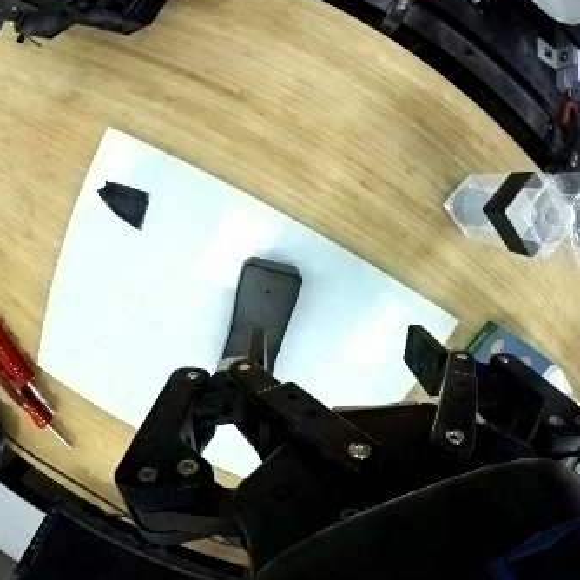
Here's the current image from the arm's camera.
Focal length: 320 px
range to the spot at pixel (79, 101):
0.23 m
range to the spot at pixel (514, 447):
0.07 m
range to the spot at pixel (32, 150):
0.24 m
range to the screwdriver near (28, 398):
0.31 m
